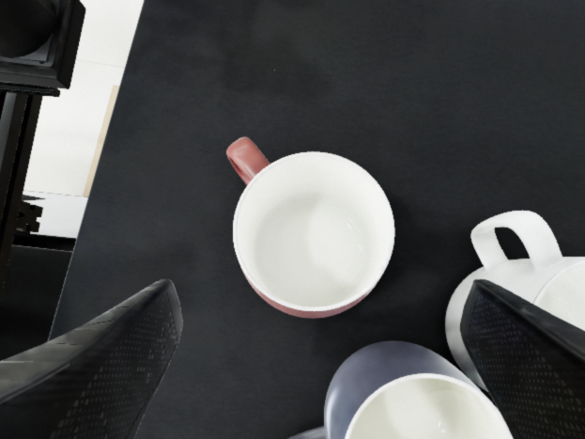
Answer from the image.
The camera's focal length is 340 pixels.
A grasp on the red cup at (x=321, y=234) requires a jaw opening of about 82mm.
